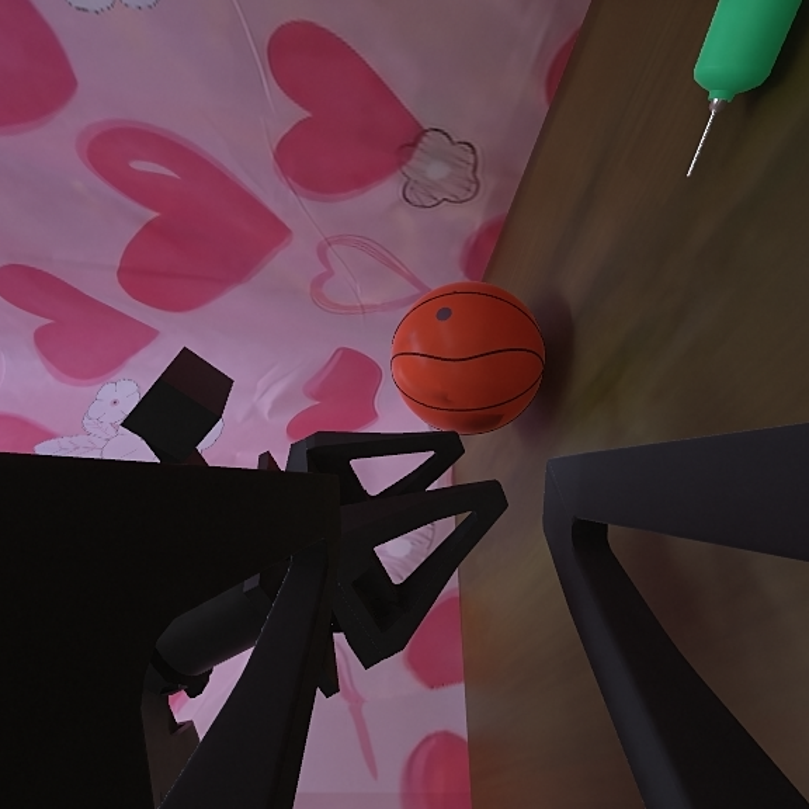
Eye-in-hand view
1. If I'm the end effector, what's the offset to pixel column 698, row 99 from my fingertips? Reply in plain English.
5.7 inches right, 5.6 inches up and 7.2 inches forward in the hand's frame.
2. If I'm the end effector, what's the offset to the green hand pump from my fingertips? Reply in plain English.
5.2 inches right, 5.5 inches up and 4.9 inches forward in the hand's frame.
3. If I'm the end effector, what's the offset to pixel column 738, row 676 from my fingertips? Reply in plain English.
4.9 inches right, 4.2 inches down and 2.9 inches forward in the hand's frame.
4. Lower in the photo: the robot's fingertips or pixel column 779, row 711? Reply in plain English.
Pixel column 779, row 711 is lower in the photo.
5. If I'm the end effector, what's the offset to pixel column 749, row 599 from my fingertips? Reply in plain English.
5.0 inches right, 3.0 inches down and 3.1 inches forward in the hand's frame.
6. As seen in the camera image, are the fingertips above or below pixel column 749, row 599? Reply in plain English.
In the camera image, the fingertips are above pixel column 749, row 599.
